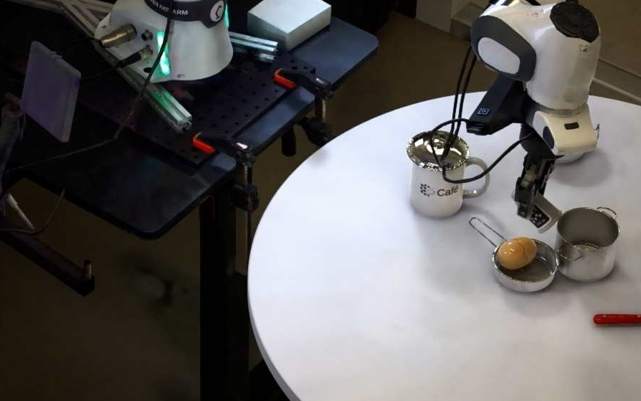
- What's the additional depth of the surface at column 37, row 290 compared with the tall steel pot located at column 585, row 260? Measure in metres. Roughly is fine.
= 1.0
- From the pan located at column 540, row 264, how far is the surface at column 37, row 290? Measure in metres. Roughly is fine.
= 1.3
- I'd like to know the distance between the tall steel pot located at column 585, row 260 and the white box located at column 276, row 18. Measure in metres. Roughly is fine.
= 0.7
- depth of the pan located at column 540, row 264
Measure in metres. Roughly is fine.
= 3.6
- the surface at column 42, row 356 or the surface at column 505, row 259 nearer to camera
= surface at column 505, row 259
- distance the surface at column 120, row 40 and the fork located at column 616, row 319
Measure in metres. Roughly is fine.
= 0.9
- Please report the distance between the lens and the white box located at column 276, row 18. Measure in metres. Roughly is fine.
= 3.9
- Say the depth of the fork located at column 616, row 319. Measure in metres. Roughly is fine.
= 3.5
